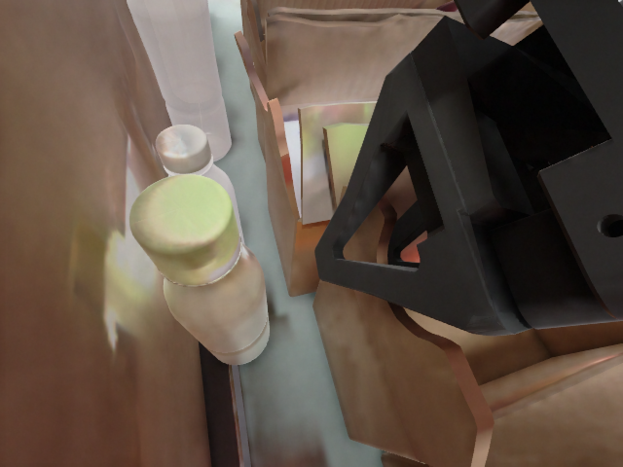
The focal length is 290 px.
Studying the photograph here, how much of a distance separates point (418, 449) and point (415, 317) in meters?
0.185

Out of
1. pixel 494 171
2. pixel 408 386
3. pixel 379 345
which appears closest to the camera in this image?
pixel 494 171

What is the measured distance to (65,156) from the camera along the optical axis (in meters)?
0.110

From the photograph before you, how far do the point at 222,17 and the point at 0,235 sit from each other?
66.4cm

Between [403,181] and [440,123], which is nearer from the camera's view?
[440,123]

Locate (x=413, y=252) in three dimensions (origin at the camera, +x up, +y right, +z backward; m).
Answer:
(-0.015, 0.081, -0.232)

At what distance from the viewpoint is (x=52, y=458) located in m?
0.073

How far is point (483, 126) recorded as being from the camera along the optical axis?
65 mm

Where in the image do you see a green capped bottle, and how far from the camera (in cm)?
(217,306), 13.7 cm

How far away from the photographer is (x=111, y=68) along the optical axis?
18.6 centimetres

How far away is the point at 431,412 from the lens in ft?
0.297

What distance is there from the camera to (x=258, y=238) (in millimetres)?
316

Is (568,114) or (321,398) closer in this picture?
(568,114)

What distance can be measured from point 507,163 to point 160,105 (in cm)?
35.3

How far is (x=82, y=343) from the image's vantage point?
3.74 inches

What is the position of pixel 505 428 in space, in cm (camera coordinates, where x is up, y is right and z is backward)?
(-7.8, 7.8, -11.7)

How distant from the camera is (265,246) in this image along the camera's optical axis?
311 millimetres

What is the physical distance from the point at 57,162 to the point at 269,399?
21.6 cm
